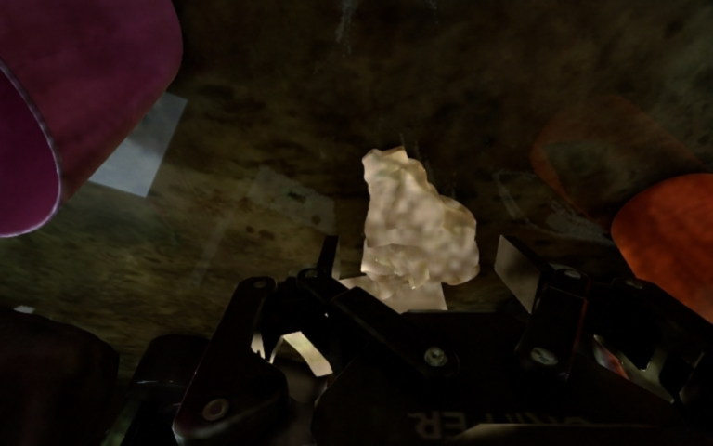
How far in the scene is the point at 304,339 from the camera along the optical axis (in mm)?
286

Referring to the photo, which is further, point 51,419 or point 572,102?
point 51,419

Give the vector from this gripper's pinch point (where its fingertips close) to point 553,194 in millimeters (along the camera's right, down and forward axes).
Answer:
(81, -27, -1)

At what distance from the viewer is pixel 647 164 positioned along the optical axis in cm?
15.6

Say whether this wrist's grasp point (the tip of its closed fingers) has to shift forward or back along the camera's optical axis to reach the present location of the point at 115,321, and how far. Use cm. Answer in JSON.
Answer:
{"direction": "forward", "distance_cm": 10.3}

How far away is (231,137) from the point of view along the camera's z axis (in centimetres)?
14.7

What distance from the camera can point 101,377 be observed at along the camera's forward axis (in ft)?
0.941

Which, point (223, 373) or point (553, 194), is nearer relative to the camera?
point (223, 373)

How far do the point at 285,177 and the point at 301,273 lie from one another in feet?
0.231

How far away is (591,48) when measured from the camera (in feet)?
0.393

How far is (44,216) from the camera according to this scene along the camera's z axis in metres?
0.078

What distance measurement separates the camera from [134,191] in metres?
0.171

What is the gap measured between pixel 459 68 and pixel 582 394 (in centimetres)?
12.1

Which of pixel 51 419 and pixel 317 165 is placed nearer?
pixel 317 165

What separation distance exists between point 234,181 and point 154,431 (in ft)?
1.108

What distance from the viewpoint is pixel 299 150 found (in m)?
0.152

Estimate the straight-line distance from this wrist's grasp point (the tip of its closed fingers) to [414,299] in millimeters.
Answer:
88

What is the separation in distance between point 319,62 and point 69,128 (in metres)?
0.091

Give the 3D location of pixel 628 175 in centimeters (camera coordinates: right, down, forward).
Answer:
(14.9, -2.6, 16.0)

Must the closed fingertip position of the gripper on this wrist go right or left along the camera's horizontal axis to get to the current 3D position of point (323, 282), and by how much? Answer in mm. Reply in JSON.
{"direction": "left", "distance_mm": 45}

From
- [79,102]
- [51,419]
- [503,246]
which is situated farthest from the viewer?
[51,419]

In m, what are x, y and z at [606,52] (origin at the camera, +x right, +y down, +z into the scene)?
(0.103, -0.070, 0.121)

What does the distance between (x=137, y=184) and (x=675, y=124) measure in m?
0.282

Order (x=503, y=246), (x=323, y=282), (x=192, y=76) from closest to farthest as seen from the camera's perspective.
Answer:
(x=323, y=282) → (x=192, y=76) → (x=503, y=246)

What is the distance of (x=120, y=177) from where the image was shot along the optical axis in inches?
6.46

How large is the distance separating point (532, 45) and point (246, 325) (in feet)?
0.492

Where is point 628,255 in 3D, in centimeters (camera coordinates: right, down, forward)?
(15.4, 1.8, 16.5)
